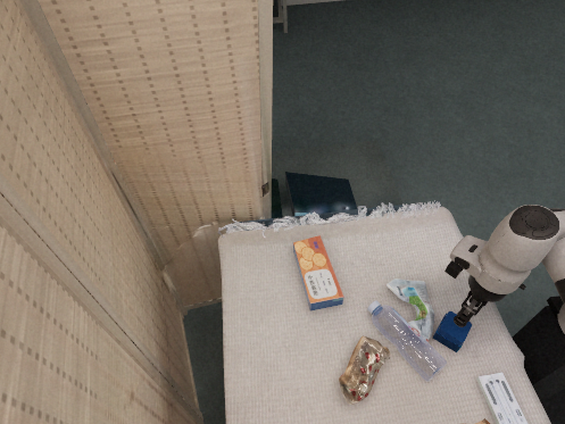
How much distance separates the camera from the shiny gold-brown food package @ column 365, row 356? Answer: 959 millimetres.
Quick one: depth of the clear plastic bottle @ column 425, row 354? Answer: 948 millimetres.
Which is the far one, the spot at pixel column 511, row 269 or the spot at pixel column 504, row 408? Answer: The spot at pixel column 504, row 408.
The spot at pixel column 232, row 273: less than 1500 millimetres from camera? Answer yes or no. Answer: Yes.
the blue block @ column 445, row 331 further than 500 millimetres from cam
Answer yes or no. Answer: Yes.
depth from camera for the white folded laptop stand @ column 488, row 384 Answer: 949 millimetres.
